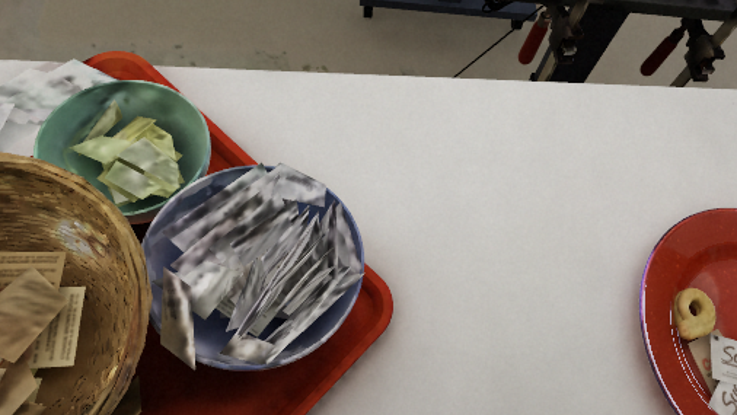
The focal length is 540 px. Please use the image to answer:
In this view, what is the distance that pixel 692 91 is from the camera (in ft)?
1.936

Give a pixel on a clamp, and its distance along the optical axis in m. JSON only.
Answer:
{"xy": [562, 51], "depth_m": 0.652}

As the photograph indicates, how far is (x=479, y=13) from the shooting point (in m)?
1.734

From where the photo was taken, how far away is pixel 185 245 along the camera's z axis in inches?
15.08

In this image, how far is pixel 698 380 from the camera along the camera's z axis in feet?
1.449

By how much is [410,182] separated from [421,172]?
0.65 inches

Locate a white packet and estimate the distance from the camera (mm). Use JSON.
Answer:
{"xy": [727, 367], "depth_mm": 434}

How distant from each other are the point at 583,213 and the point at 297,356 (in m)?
0.310

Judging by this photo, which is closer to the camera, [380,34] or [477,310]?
[477,310]

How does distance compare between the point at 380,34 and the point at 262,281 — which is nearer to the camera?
the point at 262,281

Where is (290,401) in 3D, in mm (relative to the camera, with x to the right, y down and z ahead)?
(-57, 145, 410)

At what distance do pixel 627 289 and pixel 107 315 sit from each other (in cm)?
43.4

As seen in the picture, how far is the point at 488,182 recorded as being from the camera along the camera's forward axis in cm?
51.3

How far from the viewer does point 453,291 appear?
463mm

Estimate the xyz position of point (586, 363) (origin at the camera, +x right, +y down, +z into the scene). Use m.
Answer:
(0.188, 0.135, 0.444)

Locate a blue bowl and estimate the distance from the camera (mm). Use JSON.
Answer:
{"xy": [300, 254], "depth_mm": 414}

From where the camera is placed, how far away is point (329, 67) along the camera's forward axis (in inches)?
66.35

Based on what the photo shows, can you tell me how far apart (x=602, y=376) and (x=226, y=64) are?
1.470 m

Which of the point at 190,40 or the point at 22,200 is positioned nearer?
the point at 22,200

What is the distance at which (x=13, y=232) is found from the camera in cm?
42.1
